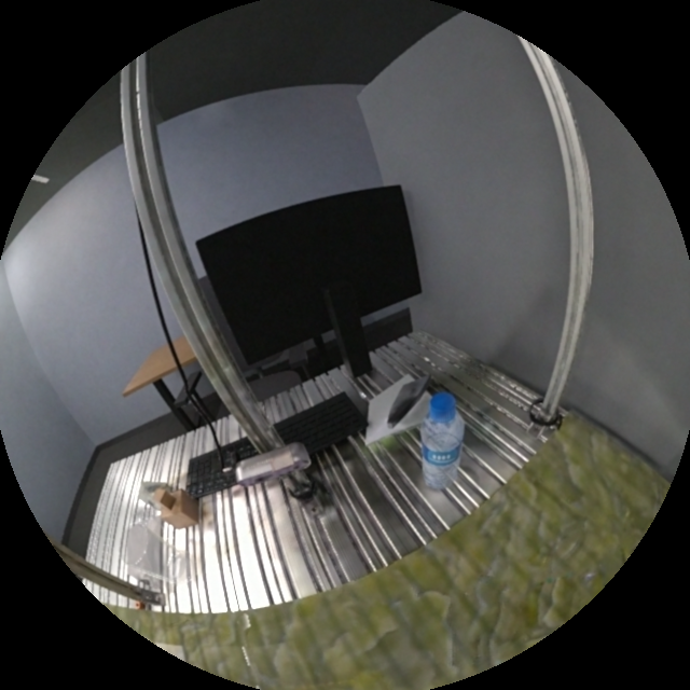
Give the depth of the spot at pixel 309,334 relative to the camera.
[A] 61 cm
[B] 41 cm
[C] 92 cm
Answer: [A] 61 cm
What is the distance between the camera and the brown block located at 181,502?
[A] 33 cm
[B] 65 cm
Answer: [A] 33 cm
closer one? the clear water bottle located at 444,473 / the spot at pixel 155,230
[A] the clear water bottle located at 444,473
[B] the spot at pixel 155,230
Answer: [B] the spot at pixel 155,230
